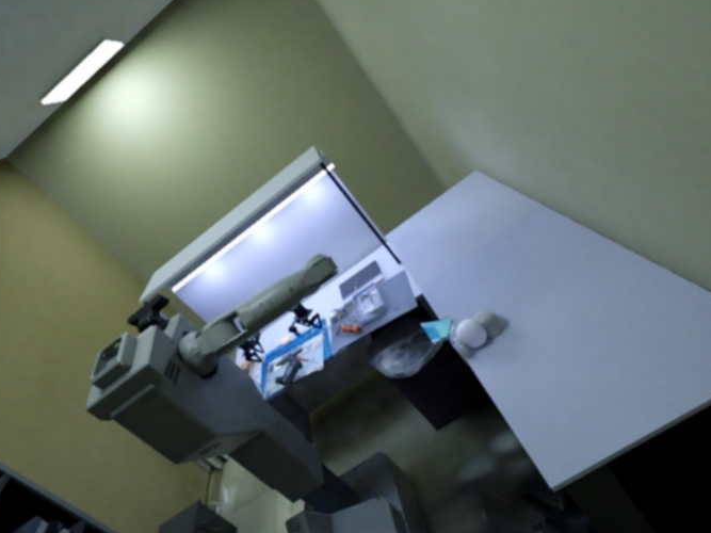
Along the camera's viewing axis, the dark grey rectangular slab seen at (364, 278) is 2.3 m out.
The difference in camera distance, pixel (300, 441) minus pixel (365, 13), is -0.4 m.
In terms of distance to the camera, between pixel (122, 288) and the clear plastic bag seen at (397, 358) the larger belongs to pixel (122, 288).
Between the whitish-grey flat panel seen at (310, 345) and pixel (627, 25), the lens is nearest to pixel (627, 25).
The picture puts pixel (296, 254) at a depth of 2.4 m.
